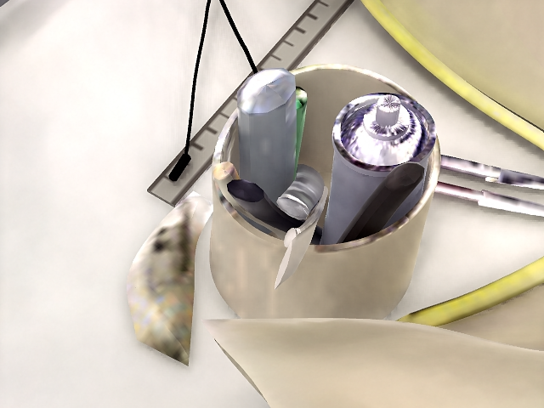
Checking: how far is pixel <337, 391> from my camera right now?
(a) 79.5 centimeters (b) 43.0 centimeters
b
Pixel <316, 179> is how far from the camera?
(a) 146.5 centimeters (b) 59.8 centimeters (c) 93.6 centimeters
b
Where along the depth axis is pixel <322, 299>, counting from the camera?
(a) 141.6 centimeters (b) 88.8 centimeters (c) 55.7 centimeters (d) 34.9 centimeters
c
